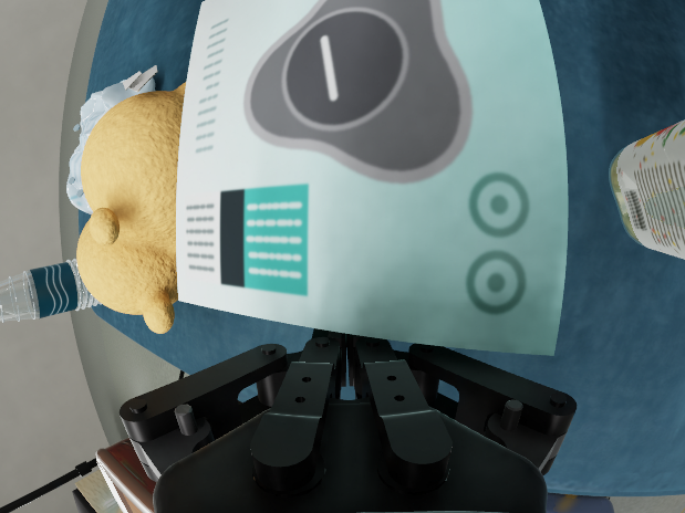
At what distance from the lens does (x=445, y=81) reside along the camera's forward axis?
0.295ft

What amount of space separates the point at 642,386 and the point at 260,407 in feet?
0.790

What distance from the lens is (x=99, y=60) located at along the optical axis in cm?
35.5

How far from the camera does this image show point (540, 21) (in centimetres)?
7.4

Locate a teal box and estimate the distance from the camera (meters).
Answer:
[382,213], 0.102 meters

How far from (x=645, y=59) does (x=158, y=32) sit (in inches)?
18.35

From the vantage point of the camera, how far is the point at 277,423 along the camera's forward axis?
6.0 centimetres

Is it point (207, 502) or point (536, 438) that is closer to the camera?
point (207, 502)

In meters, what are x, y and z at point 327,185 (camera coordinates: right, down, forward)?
(-0.005, -0.024, 0.110)

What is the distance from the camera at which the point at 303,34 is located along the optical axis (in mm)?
109

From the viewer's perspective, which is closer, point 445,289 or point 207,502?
point 207,502

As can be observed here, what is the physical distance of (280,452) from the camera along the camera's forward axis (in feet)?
0.169

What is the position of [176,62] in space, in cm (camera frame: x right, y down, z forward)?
(-17.5, -20.6, 27.4)

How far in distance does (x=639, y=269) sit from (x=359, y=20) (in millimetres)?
204

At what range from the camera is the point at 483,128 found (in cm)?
8.7

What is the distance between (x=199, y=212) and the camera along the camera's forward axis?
137 mm

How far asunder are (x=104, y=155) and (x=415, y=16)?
18.1 centimetres

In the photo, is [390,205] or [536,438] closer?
[536,438]
